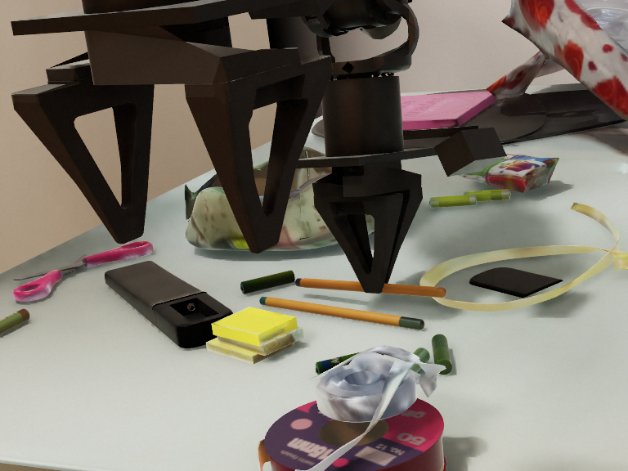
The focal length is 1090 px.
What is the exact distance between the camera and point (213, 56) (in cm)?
38.6

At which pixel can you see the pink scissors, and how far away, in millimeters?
[38, 290], 921 millimeters

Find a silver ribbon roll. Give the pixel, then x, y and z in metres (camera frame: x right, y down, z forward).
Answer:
(366, 379), at (0.027, 0.075, 0.568)

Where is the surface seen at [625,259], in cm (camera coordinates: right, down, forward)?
(22.8, 1.8, 80.1)

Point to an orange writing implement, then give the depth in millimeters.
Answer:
(392, 289), 785 millimeters

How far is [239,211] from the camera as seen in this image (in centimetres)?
42.5

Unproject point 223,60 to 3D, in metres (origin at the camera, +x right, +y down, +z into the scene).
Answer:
(-0.032, -0.062, 0.385)

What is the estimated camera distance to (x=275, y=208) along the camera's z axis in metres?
0.439

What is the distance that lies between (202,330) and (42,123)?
334 mm

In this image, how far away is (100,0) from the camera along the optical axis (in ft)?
1.360

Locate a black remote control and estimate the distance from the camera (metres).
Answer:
[145, 289], 0.863 metres

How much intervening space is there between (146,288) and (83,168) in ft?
1.352

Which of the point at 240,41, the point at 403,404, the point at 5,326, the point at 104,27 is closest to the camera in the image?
the point at 104,27

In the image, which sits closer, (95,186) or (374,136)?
(95,186)

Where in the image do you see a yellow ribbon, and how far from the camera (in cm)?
[450, 266], 85.7 cm

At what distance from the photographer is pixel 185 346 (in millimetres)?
765

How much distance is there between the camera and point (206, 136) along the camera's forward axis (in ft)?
1.331

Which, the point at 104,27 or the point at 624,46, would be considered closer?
the point at 104,27

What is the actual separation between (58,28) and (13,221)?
6.383 ft

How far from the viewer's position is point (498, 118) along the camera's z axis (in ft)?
4.601

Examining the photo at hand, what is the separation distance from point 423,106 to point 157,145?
0.749 m

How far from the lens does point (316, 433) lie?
1.838ft
